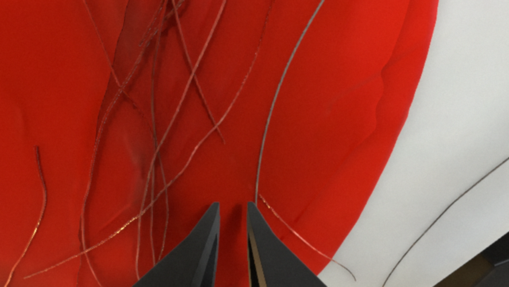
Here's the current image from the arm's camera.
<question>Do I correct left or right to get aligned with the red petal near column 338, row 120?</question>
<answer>right</answer>
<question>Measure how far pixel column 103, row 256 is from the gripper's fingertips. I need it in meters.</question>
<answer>about 0.107 m</answer>
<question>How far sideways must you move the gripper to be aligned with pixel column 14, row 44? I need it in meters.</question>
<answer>left: 0.083 m</answer>
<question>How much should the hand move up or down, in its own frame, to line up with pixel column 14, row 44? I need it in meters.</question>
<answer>up: 0.080 m</answer>
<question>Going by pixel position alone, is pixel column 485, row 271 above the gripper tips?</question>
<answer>no</answer>
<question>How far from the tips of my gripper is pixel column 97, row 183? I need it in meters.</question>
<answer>about 0.078 m</answer>
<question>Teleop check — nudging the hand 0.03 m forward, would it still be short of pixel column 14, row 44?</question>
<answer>no</answer>
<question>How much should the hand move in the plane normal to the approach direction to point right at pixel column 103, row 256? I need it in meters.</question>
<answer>left: 0.092 m; down: 0.052 m</answer>
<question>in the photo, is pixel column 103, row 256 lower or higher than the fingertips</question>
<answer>lower</answer>
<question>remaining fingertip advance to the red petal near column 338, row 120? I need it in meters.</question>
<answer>about 0.015 m</answer>
